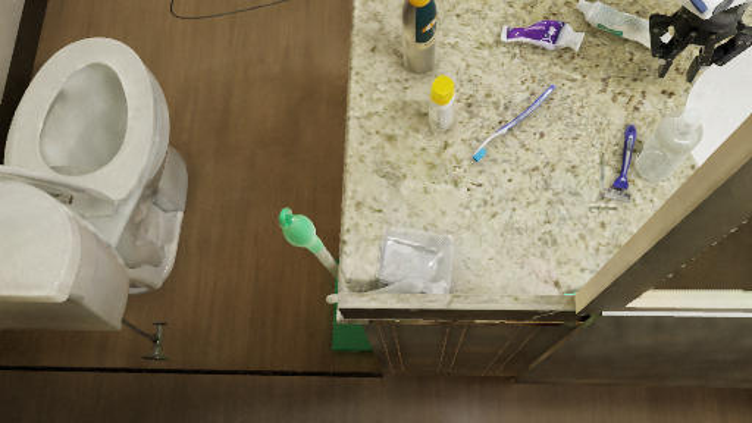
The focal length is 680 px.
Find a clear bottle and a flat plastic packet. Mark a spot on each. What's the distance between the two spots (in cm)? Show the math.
Clear bottle: pixel (660, 165), depth ≈ 96.9 cm
Flat plastic packet: pixel (414, 262), depth ≈ 100.0 cm
Difference across the image ≈ 37.5 cm
Depth difference = 100.0 - 96.9 = 3.1 cm
Distance = sqrt(difference across the image^2 + depth difference^2) = sqrt(37.5^2 + 3.1^2) = 37.6 cm
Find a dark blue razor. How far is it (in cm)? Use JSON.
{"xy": [627, 152], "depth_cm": 102.3}
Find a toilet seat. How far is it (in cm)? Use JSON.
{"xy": [115, 52], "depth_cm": 164.8}
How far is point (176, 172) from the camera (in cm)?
192.2
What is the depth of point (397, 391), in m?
1.75
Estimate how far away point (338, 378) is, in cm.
177.3
